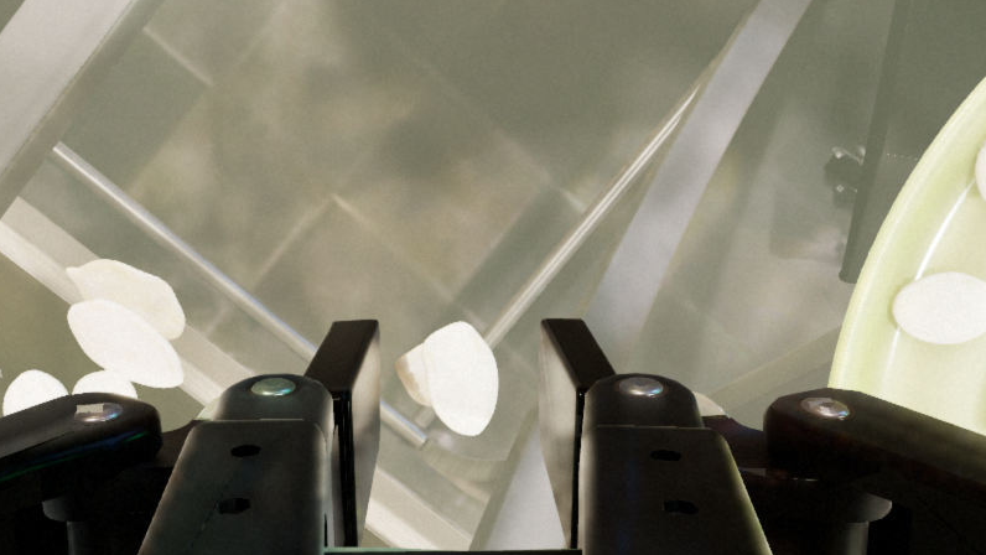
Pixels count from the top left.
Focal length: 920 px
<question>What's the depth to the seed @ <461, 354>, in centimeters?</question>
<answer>15.2 centimeters.</answer>
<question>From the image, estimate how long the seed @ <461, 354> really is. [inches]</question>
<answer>0.8 inches.</answer>
